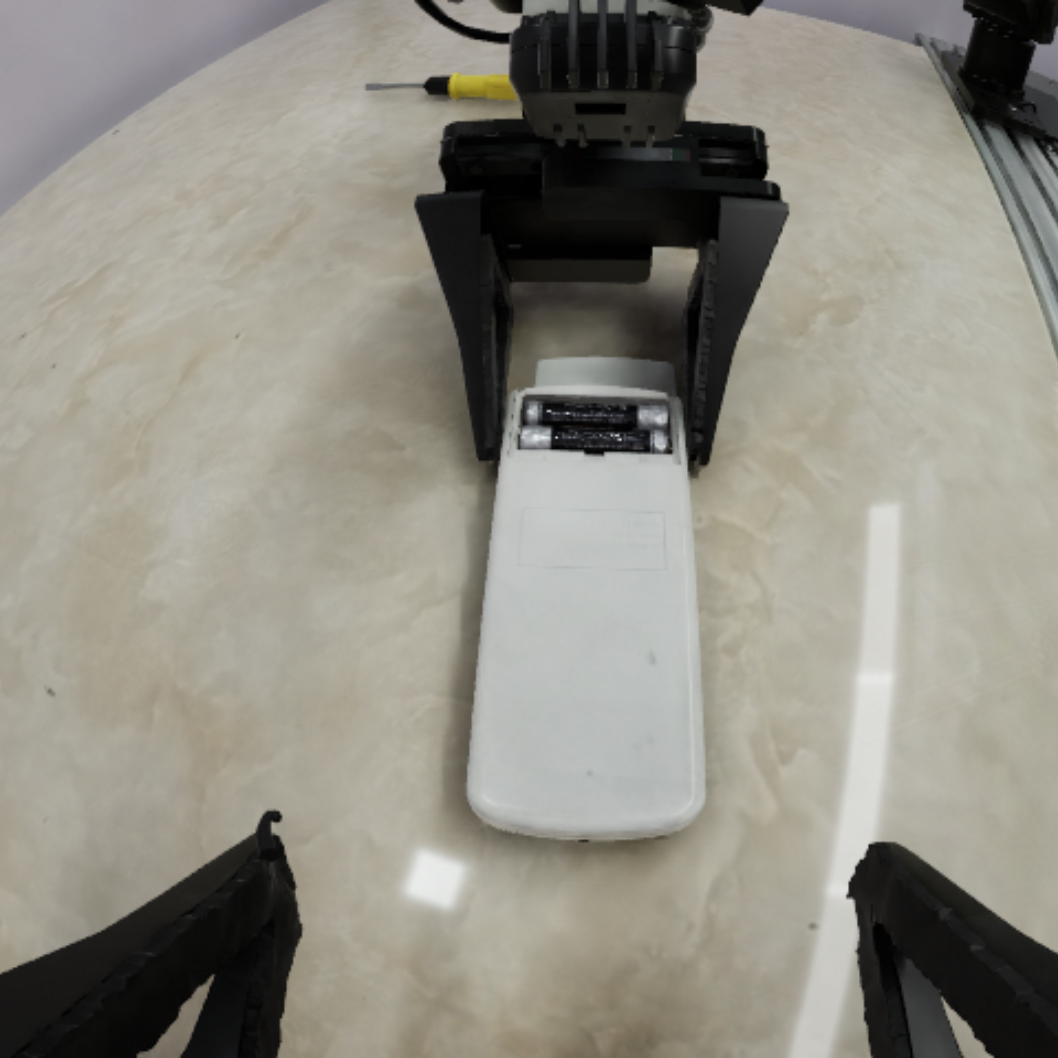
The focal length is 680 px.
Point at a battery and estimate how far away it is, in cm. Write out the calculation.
Position in the image: (594, 437)
Opposite edges: (517, 439), (667, 444)
Apparent span = sqrt((667 - 517)**2 + (444 - 439)**2) = 150 px
True span ~ 4.3 cm
Depth = focal length * true span / apparent span = 680 * 4.3 / 150 = 19.5 cm
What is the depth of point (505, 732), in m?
0.145
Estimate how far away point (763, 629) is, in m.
0.181
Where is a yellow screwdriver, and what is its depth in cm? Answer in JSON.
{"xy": [486, 87], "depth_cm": 36.8}
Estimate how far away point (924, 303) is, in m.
0.267
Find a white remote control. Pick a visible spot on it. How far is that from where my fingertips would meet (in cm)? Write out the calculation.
Where the fingertips would meet: pixel (574, 883), depth ~ 8.9 cm
White remote control: pixel (594, 631), depth ~ 15.9 cm
Forward = object depth - fingertip depth = 15.9 - 8.9 = 7.0 cm
Right of the fingertips ~ 0.4 cm
Down from the fingertips ~ -2.7 cm
Distance = sqrt(forward**2 + right**2 + down**2) = sqrt(7.0**2 + 0.4**2 + (-2.7)**2) = 7.5 cm
